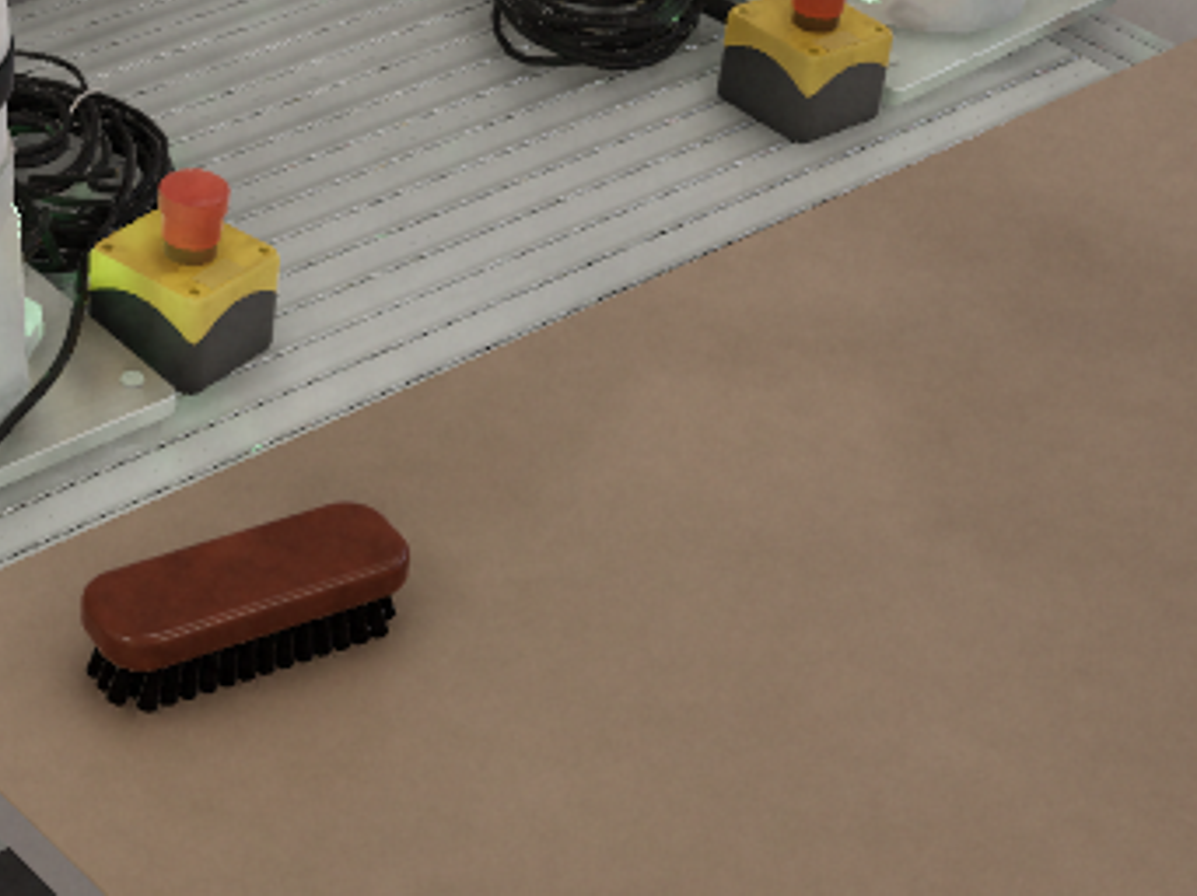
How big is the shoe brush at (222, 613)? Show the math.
Actual size ~ 13.7 cm
Edge pixels: (91, 653), (408, 557)
Size in pixels = sqrt((408 - 91)**2 + (653 - 557)**2) = 331 px
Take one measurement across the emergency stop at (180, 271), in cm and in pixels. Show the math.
Actual size ~ 9.8 cm
Edge pixels: (133, 224), (262, 353)
Size in pixels = sqrt((262 - 133)**2 + (353 - 224)**2) = 182 px
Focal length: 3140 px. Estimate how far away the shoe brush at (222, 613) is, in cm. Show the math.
Depth = focal length * actual size / size in pixels = 3140 * 13.7 / 331 = 130.0 cm
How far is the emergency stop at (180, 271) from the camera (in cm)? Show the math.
Depth = focal length * actual size / size in pixels = 3140 * 9.8 / 182 = 169.1 cm
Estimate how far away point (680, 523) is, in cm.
137.1
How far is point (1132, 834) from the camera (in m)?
1.216
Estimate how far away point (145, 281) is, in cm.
165.1
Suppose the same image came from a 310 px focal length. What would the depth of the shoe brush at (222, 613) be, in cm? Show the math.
Depth = focal length * actual size / size in pixels = 310 * 13.7 / 331 = 12.8 cm
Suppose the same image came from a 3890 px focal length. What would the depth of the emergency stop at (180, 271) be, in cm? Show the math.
Depth = focal length * actual size / size in pixels = 3890 * 9.8 / 182 = 209.5 cm
